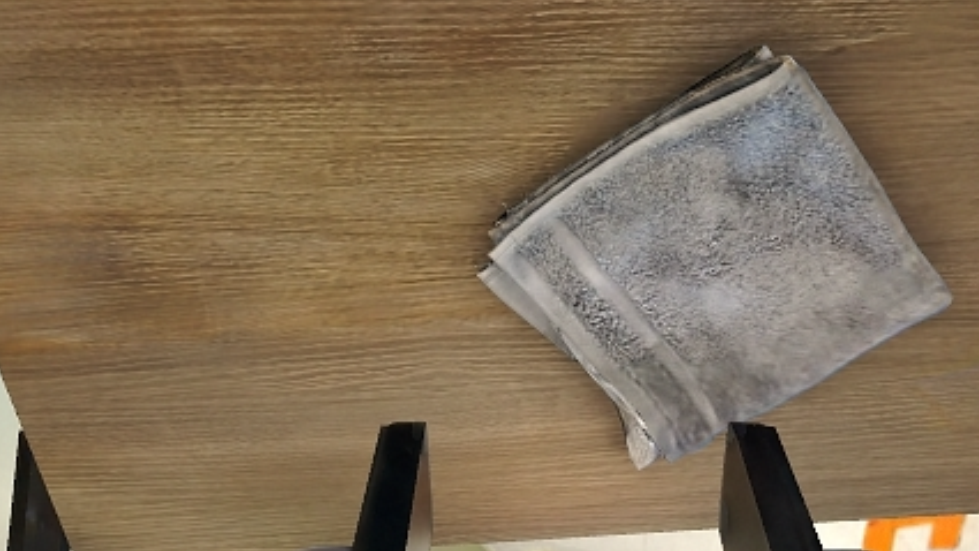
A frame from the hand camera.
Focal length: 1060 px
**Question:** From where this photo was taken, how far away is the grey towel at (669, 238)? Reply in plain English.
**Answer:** From where the picture was taken, the grey towel is about 49.2 centimeters away.

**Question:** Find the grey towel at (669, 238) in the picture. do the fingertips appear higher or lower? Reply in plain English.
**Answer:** In the picture, the fingertips appear lower than the grey towel at (669, 238).

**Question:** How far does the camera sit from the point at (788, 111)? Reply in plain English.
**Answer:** The scene depth at the point at (788, 111) is 44.7 centimeters.

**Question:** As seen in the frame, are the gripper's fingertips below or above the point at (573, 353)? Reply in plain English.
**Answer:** In the frame, the gripper's fingertips are below the point at (573, 353).

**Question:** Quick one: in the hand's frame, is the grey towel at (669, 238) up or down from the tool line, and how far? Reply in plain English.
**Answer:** In the gripper frame, the vertical correction needed to align with the grey towel at (669, 238) is 10.0 centimeters down.

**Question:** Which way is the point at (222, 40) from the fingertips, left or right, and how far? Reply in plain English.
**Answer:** The left/right displacement of the point at (222, 40) relative to the tool tip is 13.8 centimeters to the left.

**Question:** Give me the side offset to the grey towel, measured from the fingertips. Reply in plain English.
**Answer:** I need to move sideways to line up with the grey towel, and the move is 6.1 centimeters to the right.

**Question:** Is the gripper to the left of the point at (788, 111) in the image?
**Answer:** yes

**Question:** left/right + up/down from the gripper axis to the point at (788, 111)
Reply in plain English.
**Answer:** To line the gripper up with the point at (788, 111) in its own frame, it should move 10.5 centimeters to the right and 3.3 centimeters down.

